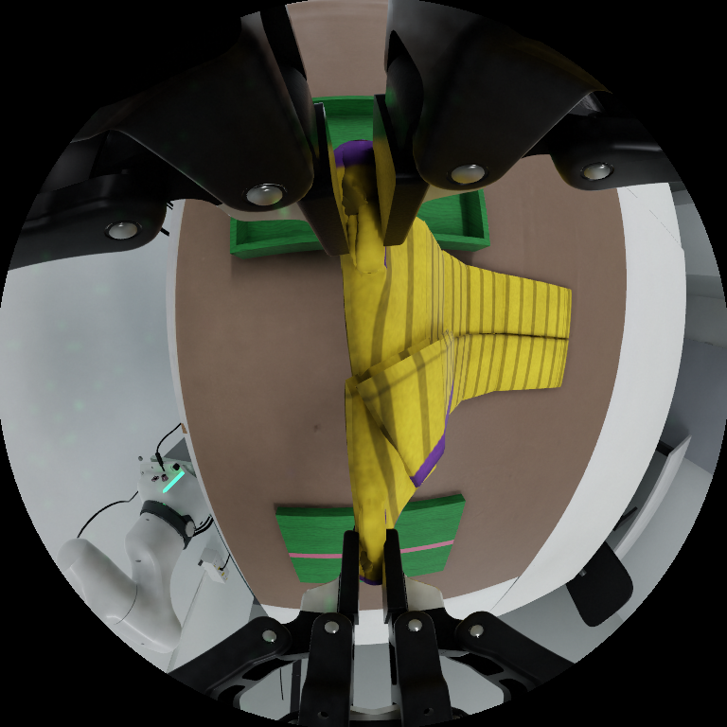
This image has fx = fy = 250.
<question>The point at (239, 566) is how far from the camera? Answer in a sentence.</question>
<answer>Looking through the camera, the point at (239, 566) is about 0.388m away.</answer>
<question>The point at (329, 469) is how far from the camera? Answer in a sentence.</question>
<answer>Looking through the camera, the point at (329, 469) is about 0.337m away.</answer>
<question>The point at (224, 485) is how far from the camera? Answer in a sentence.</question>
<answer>Looking through the camera, the point at (224, 485) is about 0.335m away.</answer>
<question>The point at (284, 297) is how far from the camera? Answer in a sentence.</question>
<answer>Looking through the camera, the point at (284, 297) is about 0.283m away.</answer>
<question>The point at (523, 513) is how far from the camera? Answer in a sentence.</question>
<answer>Looking through the camera, the point at (523, 513) is about 0.406m away.</answer>
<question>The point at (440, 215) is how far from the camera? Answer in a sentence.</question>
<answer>Looking through the camera, the point at (440, 215) is about 0.268m away.</answer>
